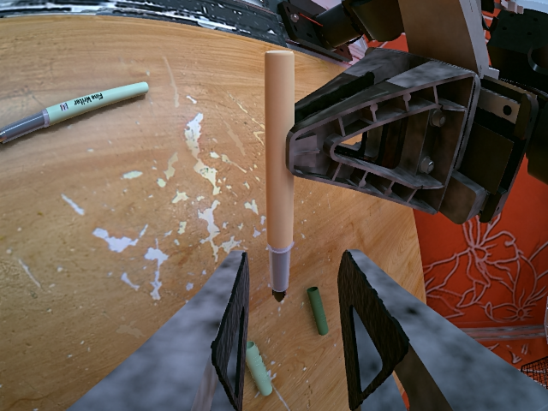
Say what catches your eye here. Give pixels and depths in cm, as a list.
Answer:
- light green pen cap (262, 379): 21.6 cm
- dark green pen cap (317, 305): 28.7 cm

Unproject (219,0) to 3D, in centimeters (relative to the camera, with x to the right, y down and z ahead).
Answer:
(-6.3, -23.9, 26.6)

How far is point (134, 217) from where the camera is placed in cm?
17.5

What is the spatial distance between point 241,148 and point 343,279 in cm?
19.0

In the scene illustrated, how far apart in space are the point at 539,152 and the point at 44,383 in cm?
32.9

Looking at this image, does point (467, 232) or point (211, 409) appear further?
point (467, 232)

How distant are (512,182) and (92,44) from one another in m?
0.276

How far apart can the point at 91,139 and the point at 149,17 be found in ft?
0.436

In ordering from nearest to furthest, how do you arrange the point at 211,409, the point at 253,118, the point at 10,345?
the point at 211,409, the point at 10,345, the point at 253,118

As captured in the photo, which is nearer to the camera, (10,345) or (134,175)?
(10,345)

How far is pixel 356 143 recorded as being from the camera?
145 mm

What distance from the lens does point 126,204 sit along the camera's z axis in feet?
0.564

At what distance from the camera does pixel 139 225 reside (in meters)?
0.177

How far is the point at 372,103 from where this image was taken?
88 millimetres

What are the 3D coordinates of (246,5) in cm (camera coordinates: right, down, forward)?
(-3.6, -25.6, 30.0)

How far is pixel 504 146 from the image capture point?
8.6 centimetres

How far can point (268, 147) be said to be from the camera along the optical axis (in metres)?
0.096

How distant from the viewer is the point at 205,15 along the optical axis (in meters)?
0.248
